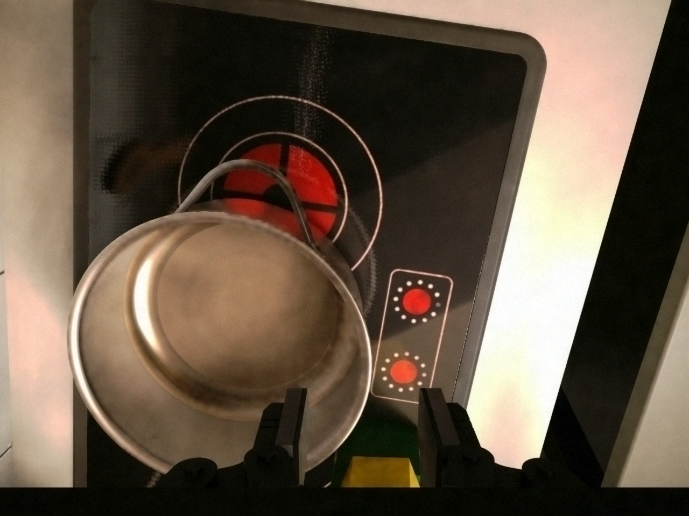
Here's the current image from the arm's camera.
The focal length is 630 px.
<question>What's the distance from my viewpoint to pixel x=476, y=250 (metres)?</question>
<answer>roughly 0.281 metres</answer>
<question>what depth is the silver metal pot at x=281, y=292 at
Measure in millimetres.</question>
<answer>roughly 294 millimetres</answer>
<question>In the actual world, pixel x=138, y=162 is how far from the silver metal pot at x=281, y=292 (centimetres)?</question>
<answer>roughly 8.6 centimetres</answer>
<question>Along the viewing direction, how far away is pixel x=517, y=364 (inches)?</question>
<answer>roughly 11.9 inches</answer>
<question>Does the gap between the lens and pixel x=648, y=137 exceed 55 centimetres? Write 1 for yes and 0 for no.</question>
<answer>1</answer>
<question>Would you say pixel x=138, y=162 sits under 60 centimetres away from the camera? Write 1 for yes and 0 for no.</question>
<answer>1</answer>
